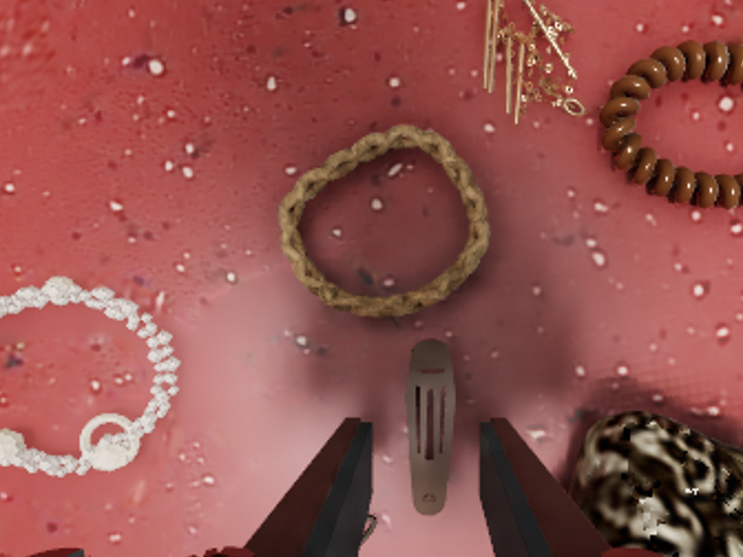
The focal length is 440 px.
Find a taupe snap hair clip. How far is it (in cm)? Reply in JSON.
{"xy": [425, 476], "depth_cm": 13.0}
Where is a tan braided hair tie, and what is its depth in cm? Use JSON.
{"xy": [423, 295], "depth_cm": 12.3}
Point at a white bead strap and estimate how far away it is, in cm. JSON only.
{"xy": [109, 445], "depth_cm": 12.7}
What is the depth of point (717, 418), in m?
0.13
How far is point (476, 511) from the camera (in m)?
0.13
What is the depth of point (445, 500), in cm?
13.2
